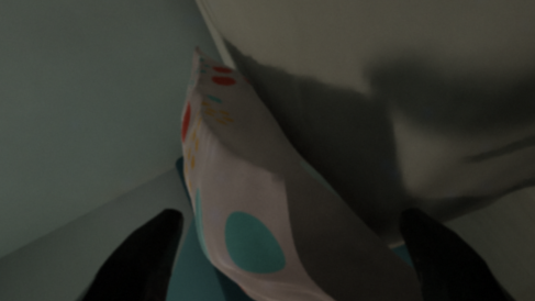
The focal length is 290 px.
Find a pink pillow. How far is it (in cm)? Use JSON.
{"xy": [347, 283], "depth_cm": 17.0}
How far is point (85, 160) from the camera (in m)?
1.26
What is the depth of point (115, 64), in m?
0.98
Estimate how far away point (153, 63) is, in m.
1.05
